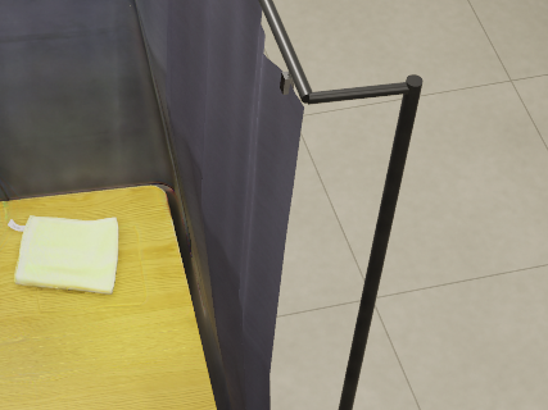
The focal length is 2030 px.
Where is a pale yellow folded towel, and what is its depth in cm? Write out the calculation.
Location: (64, 262)
Edge pixels: (19, 253), (117, 256)
Size in the image = √((117 − 19)² + (256 − 253)²) = 98 px
Actual size ≈ 18.6 cm
Depth = focal length × actual size ÷ size in the image = 2030 × 18.6 ÷ 98 = 385.3 cm
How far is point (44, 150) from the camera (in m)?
3.891
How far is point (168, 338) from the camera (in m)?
3.755
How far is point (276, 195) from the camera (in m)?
2.827
